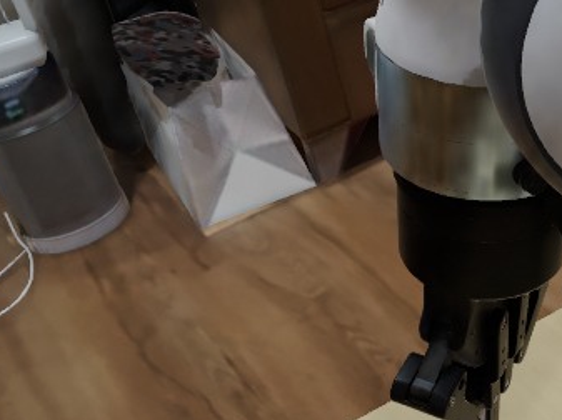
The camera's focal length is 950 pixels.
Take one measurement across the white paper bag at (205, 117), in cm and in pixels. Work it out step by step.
Physical size ≈ 44.7 cm
Edges: (150, 13), (254, 208)
Apparent size = sqrt((254 - 150)^2 + (208 - 13)^2) = 221 px
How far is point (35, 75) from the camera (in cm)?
166.0
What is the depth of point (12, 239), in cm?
191.0
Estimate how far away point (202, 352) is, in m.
1.460
